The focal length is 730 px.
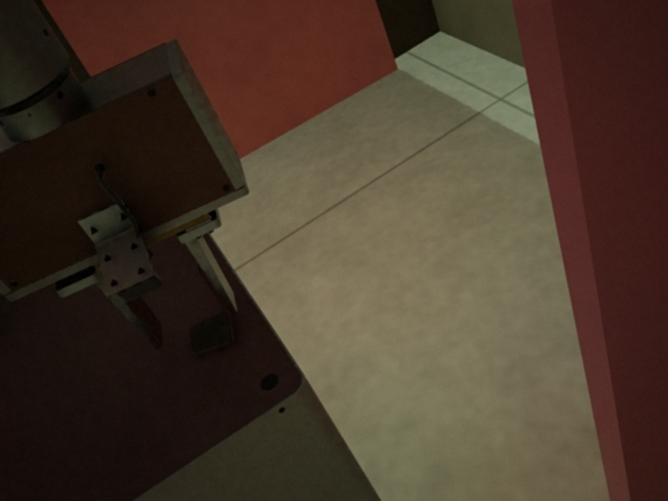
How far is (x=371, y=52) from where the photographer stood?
128.6 centimetres

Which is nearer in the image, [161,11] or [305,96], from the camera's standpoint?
[161,11]

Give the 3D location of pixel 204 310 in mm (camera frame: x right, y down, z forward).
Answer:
(-93, 43, 525)

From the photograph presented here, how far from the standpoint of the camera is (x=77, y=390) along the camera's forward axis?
0.511m

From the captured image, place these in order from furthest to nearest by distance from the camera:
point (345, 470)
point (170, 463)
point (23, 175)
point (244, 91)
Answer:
point (244, 91) → point (345, 470) → point (170, 463) → point (23, 175)

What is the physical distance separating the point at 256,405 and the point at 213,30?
84.8 cm

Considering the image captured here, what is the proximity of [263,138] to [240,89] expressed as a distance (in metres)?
0.103

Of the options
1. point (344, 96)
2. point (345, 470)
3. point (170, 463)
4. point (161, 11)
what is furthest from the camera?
point (344, 96)

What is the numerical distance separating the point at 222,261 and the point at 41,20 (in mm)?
248

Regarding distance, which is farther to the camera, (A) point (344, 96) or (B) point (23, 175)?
(A) point (344, 96)

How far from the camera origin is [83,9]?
106.1cm

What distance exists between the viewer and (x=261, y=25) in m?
1.181

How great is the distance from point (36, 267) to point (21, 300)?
0.232 metres

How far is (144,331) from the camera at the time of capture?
1.537 feet

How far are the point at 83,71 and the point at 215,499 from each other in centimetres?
84.1

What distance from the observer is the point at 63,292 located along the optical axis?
426 millimetres

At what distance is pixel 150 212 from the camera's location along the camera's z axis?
0.405 metres

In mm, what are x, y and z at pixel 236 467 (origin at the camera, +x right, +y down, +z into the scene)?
(-60, 134, 449)

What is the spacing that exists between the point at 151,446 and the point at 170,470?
25mm

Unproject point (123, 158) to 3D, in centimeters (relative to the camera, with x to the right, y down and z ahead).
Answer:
(-11.0, -4.8, 38.1)

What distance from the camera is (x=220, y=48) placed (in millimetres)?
1173

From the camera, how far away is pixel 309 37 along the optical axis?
1.225m

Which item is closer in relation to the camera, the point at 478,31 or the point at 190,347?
the point at 190,347
